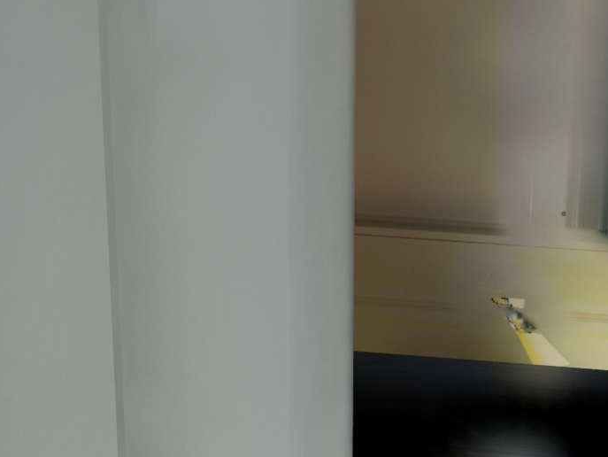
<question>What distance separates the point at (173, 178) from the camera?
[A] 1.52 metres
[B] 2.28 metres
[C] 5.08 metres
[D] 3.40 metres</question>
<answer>[D] 3.40 metres</answer>
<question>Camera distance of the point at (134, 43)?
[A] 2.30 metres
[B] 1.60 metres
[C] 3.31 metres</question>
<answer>[C] 3.31 metres</answer>
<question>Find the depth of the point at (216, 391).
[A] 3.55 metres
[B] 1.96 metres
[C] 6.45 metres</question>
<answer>[A] 3.55 metres</answer>
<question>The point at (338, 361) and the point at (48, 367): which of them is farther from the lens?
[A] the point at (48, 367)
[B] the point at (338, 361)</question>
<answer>[B] the point at (338, 361)</answer>
